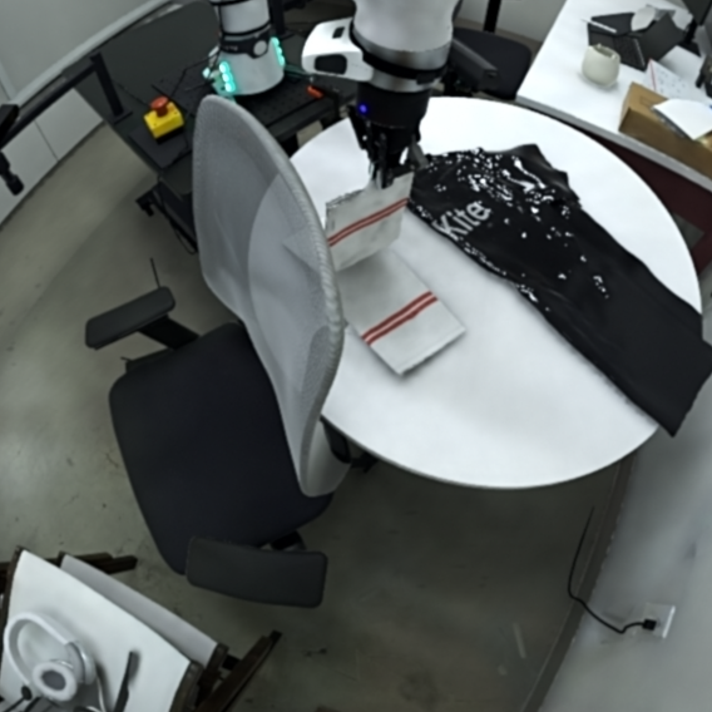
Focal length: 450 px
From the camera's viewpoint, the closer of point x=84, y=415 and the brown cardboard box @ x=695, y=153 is the brown cardboard box @ x=695, y=153.
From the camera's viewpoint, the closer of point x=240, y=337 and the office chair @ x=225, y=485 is the office chair @ x=225, y=485.
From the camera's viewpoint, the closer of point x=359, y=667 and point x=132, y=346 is point x=359, y=667.
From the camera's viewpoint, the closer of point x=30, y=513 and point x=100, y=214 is point x=30, y=513.
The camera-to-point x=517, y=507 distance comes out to 1.28m.
